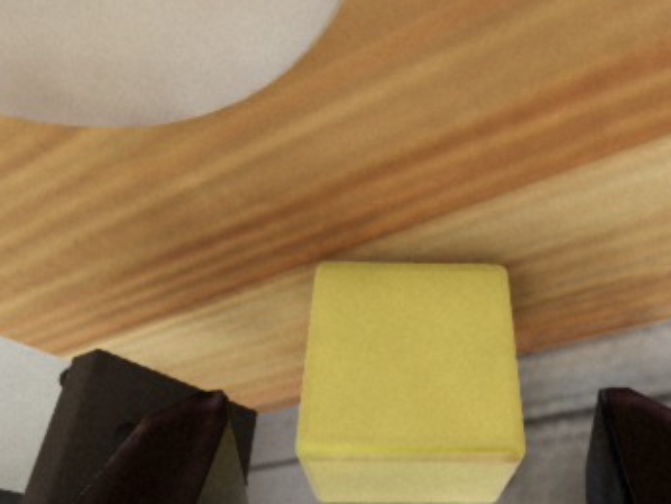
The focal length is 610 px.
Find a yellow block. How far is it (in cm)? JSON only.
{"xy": [373, 388], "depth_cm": 8.2}
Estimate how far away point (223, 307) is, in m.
0.109
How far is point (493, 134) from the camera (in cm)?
7.4
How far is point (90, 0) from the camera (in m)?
0.024
